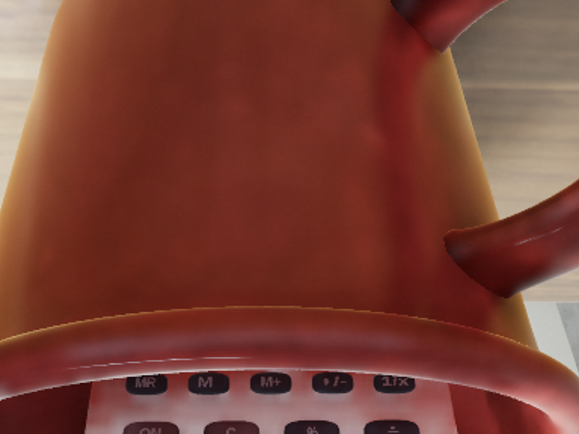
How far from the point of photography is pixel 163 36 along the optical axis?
0.079m

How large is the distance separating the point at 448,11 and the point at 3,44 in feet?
0.283

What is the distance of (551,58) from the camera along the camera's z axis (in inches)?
5.17

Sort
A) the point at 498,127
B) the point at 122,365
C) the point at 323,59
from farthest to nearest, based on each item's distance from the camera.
the point at 498,127 → the point at 323,59 → the point at 122,365

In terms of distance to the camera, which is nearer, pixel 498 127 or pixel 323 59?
pixel 323 59

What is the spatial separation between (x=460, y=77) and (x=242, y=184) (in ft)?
0.283

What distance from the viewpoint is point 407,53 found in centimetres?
8.7

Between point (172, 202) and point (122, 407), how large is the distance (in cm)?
4.3

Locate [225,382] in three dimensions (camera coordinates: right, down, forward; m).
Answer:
(-0.010, 0.025, 0.093)

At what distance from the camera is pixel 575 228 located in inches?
2.44

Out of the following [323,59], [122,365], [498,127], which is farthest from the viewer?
[498,127]

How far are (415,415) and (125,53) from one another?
67 mm

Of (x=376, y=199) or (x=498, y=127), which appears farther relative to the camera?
(x=498, y=127)

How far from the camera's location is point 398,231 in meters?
0.066

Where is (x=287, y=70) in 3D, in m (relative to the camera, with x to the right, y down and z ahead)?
(0.000, -0.018, 0.075)

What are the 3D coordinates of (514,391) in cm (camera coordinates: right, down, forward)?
(2.1, 1.6, 5.9)

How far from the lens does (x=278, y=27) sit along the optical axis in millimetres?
79

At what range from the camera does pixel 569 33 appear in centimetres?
12.6

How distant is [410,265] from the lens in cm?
6.4

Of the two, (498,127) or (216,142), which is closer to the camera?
(216,142)

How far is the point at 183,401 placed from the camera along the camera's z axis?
92mm

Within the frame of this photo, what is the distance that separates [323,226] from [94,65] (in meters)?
0.042
